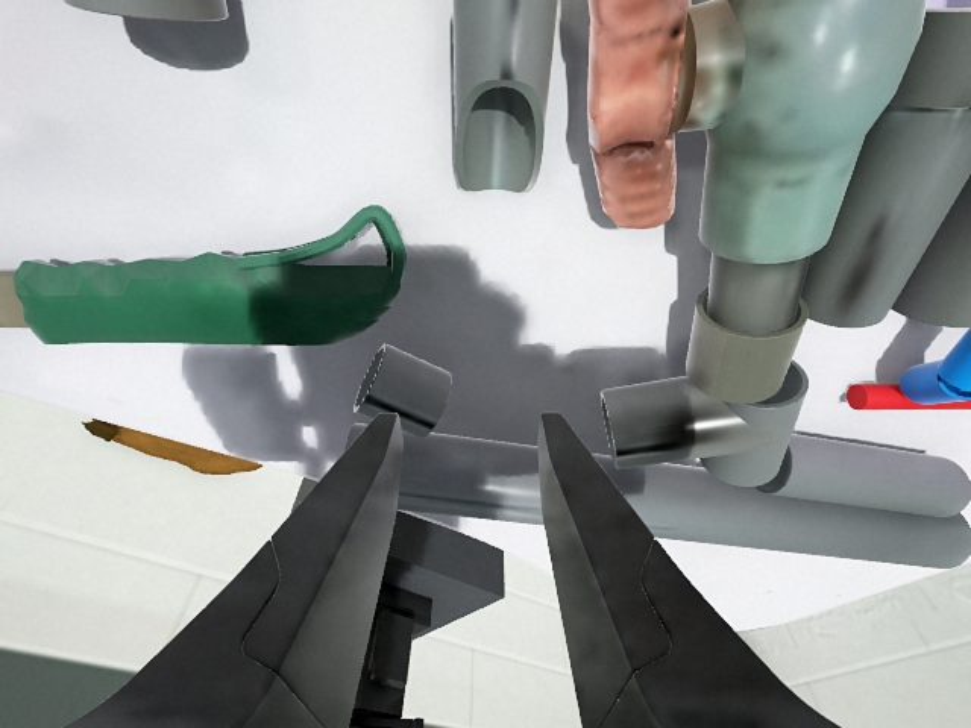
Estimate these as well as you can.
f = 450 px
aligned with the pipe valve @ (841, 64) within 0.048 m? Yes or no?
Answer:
No.
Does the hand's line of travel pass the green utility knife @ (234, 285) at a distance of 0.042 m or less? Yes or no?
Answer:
No.
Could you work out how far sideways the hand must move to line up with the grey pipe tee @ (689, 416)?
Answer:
Maybe 0.079 m to the right.
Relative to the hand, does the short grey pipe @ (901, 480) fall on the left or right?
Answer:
The answer is right.
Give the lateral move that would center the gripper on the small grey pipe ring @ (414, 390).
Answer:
From here, 0.022 m to the left.
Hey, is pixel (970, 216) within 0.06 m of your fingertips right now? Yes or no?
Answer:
No.
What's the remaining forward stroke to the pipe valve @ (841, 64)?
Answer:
Roughly 0.033 m ahead of the tips.
